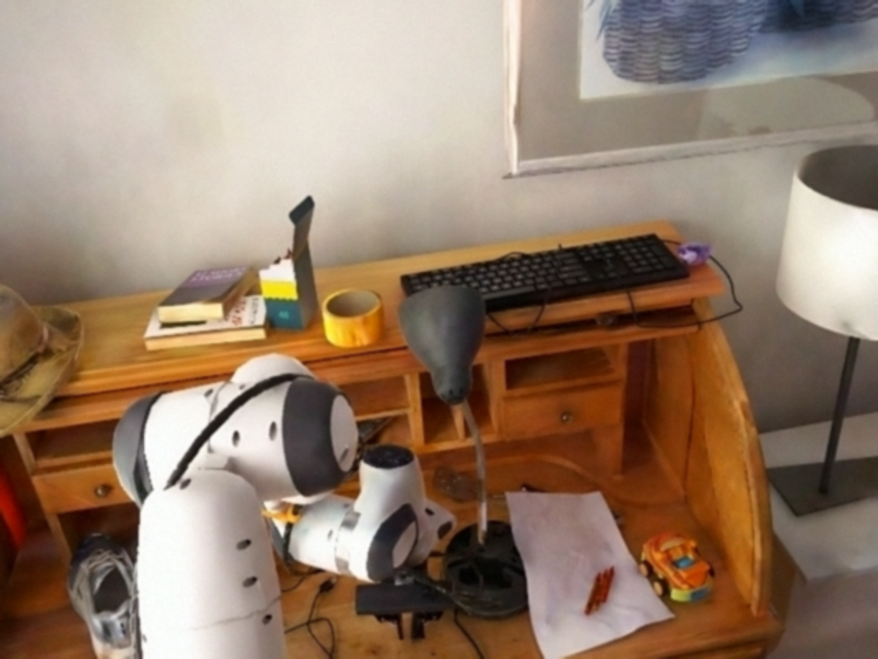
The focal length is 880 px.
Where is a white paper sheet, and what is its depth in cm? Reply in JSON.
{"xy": [554, 530], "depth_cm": 145.3}
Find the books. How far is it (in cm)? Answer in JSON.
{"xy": [183, 302], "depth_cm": 134.1}
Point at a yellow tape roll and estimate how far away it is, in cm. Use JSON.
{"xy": [357, 327], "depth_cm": 127.6}
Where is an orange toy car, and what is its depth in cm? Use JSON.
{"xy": [674, 573], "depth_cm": 137.4}
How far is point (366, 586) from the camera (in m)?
1.194
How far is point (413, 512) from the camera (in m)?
1.144
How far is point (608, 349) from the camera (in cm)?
152.7
